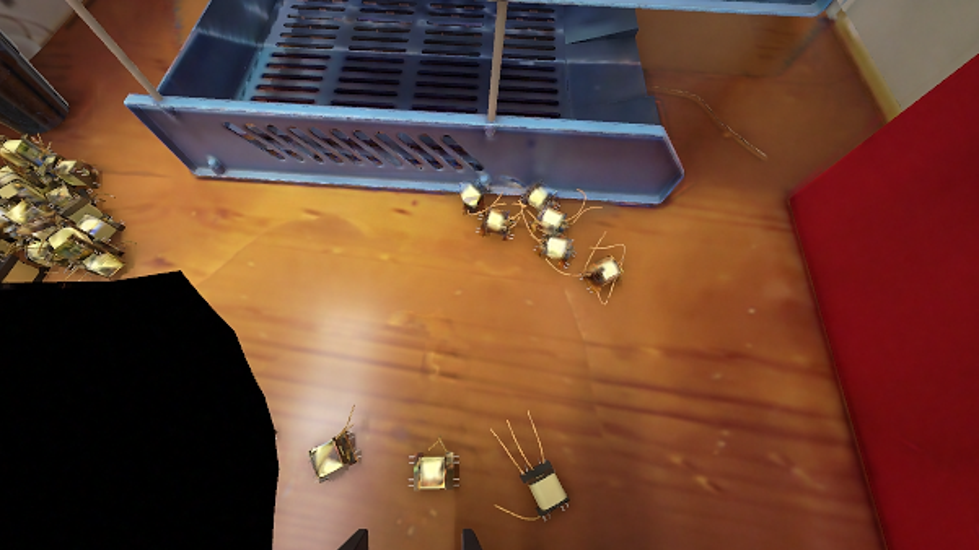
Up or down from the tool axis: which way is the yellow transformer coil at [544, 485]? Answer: down
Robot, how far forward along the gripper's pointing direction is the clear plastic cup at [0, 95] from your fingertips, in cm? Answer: 15.3 centimeters
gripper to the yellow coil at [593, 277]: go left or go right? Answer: right
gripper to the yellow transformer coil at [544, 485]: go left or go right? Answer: right
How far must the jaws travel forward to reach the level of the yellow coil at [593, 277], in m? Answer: 0.117 meters
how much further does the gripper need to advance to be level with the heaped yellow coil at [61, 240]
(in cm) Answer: 10.2 centimeters
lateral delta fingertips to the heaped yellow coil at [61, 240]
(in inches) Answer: left: 8.4 inches
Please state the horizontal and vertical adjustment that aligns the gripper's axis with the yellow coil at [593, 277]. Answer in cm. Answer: right: 9.8 centimeters and up: 7.4 centimeters
